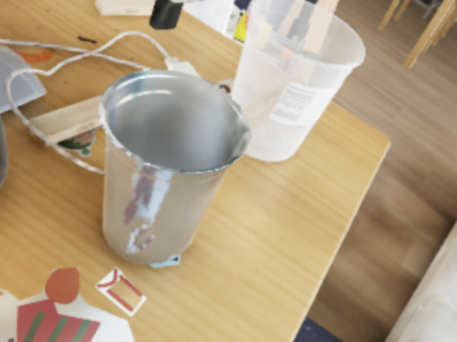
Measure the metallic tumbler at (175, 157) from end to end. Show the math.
True size ≈ 13.6 cm
Opposite edges: (173, 70), (179, 254)
Apparent size = √((179 − 173)² + (254 − 70)²) = 184 px
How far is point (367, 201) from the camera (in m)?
1.91
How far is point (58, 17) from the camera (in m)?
0.51
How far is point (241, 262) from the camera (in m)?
0.36
